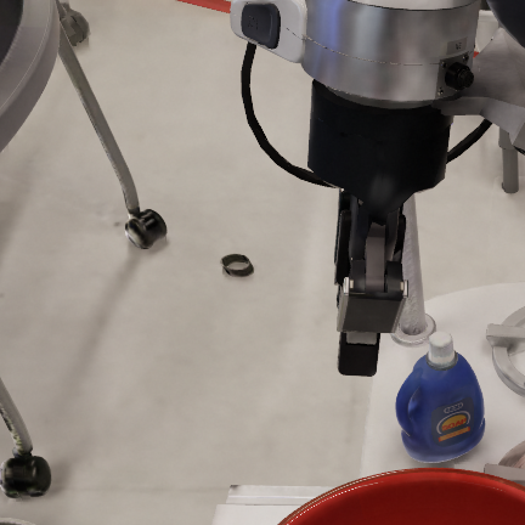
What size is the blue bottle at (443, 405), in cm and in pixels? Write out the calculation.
Actual span ~ 7.5 cm
Edge pixels: (396, 416), (483, 396)
Span in pixels = sqrt((483 - 396)**2 + (416 - 396)**2) = 89 px
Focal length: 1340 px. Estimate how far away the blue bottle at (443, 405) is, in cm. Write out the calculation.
Depth = focal length * actual span / span in pixels = 1340 * 7.5 / 89 = 112.9 cm
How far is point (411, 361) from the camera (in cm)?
123.7
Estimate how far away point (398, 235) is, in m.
0.71
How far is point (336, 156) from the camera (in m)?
0.67
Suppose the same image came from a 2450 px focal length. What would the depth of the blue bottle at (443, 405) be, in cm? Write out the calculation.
Depth = focal length * actual span / span in pixels = 2450 * 7.5 / 89 = 206.5 cm
